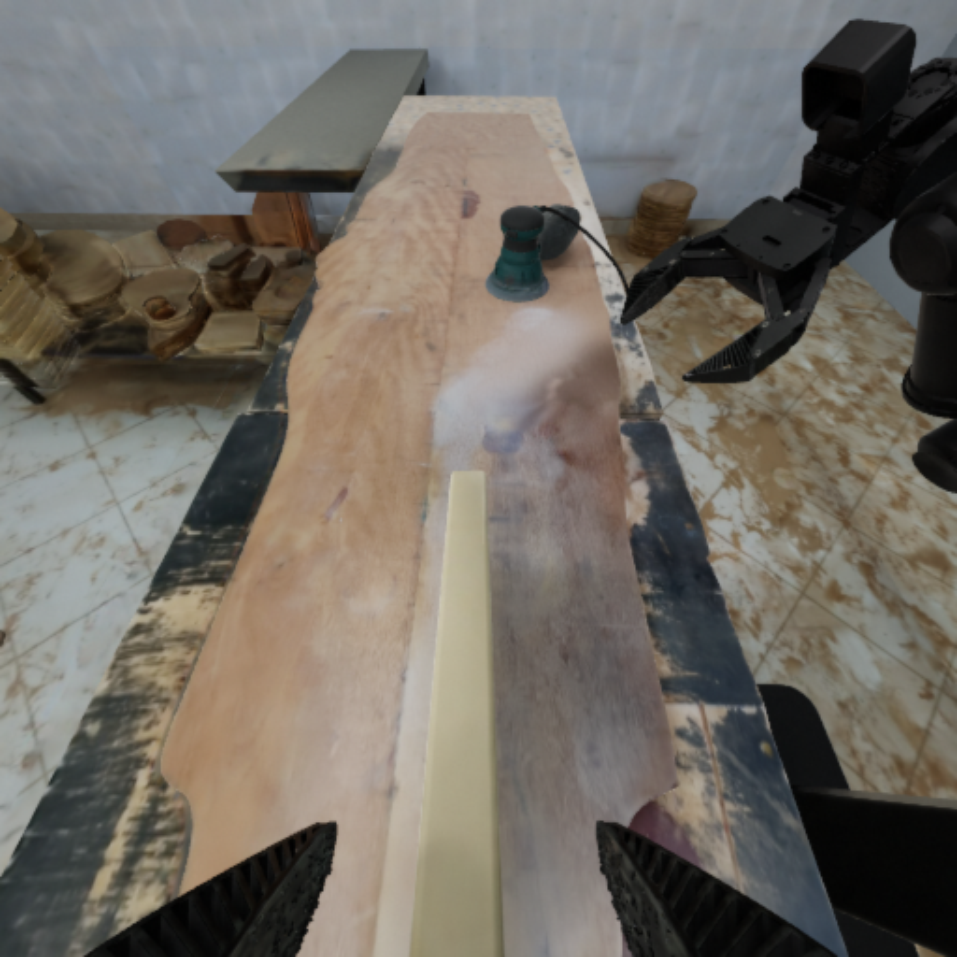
To center point x=565, y=518 on the gripper's axis, what sideways and vertical motion is required? Answer in inches. -> 4.2 in right, 2.6 in up
What is the separation between the fingertips and point x=713, y=600? Answer in inches. -> 17.1 in
so is point x=713, y=604 left of the tool tip or what
True or false? -> False
